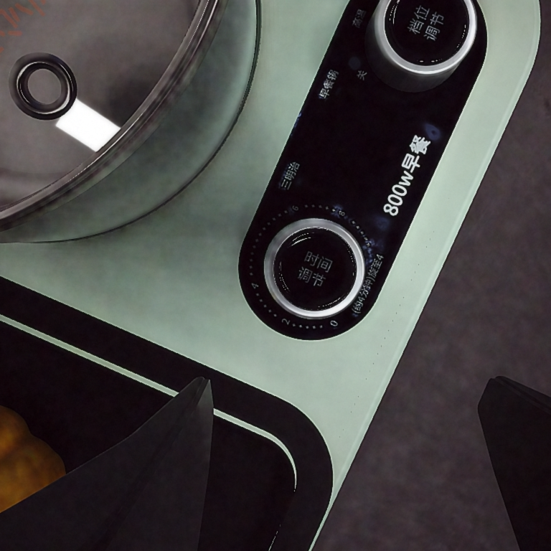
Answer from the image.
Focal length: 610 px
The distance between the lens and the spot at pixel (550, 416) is 0.09 m.
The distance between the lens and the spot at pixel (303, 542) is 0.22 m.
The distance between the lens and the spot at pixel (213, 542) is 0.23 m.
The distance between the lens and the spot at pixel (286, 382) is 0.22 m.
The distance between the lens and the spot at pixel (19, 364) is 0.23 m.
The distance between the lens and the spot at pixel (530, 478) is 0.10 m.
